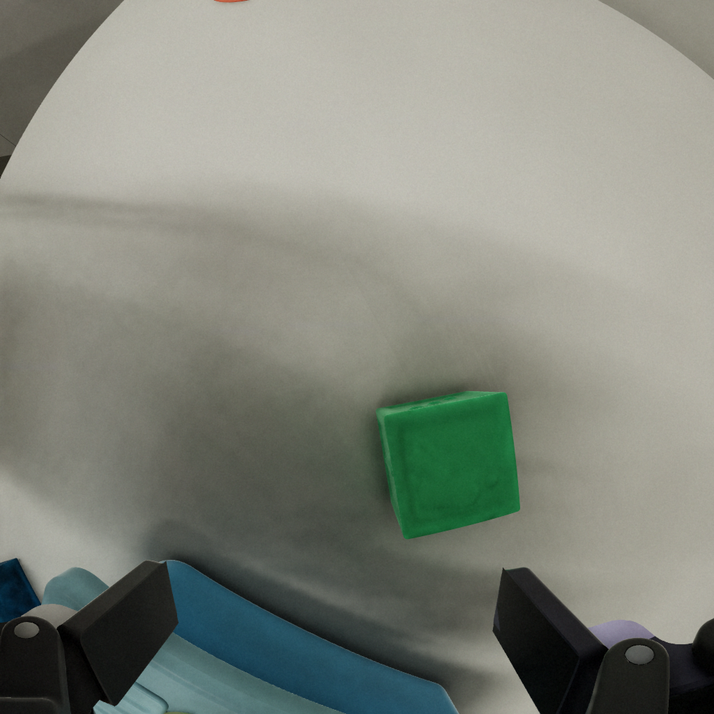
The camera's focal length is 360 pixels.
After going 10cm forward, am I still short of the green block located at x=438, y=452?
no
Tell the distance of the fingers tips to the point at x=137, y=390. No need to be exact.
17cm
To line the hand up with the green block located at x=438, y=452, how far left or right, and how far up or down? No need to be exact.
right 4cm and up 3cm
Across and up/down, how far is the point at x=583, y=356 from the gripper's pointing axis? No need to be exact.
right 15cm and up 7cm
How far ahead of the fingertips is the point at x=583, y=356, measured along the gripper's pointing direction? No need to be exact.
11cm
